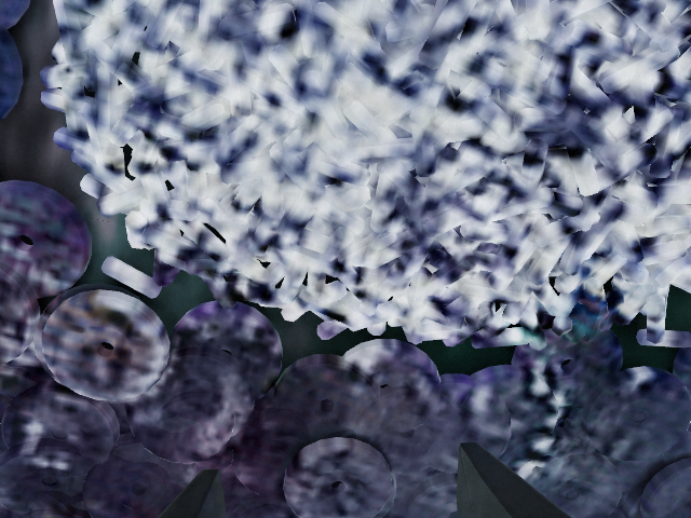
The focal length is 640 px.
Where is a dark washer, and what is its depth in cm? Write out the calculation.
Location: (330, 453)
Endpoints: (285, 477), (390, 477)
Size in the image = 390 - 285 = 105 px
Physical size: about 1.9 cm
Depth = focal length * physical size / size in the image = 640 * 1.9 / 105 = 11.6 cm
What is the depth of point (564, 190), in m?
0.097
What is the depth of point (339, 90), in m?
0.087
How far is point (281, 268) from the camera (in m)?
0.104
